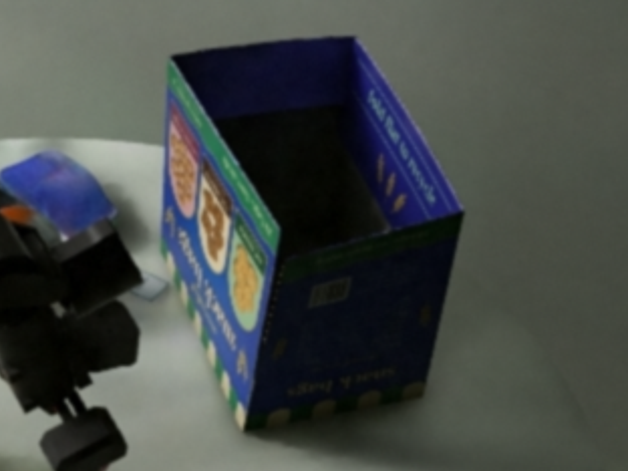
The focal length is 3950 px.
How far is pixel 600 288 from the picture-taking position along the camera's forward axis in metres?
3.948

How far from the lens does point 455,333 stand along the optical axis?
354.5 centimetres

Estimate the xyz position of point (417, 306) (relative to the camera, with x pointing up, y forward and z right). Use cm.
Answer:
(-6.1, 338.8, 8.9)

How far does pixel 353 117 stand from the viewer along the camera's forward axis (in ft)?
11.498

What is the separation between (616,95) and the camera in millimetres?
3789

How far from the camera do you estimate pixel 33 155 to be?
12.033 ft

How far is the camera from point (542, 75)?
3803 mm

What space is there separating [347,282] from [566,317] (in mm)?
701

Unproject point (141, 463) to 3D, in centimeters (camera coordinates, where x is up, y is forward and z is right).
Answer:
(-19.6, 338.6, -14.8)

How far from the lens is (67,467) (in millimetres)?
3145

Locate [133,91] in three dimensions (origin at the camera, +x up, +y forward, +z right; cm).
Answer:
(14.5, 398.5, -18.2)

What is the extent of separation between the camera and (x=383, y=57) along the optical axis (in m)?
3.853

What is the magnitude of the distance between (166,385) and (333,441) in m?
0.157

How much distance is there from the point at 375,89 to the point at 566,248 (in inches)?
20.88

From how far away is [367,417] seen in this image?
345.5cm
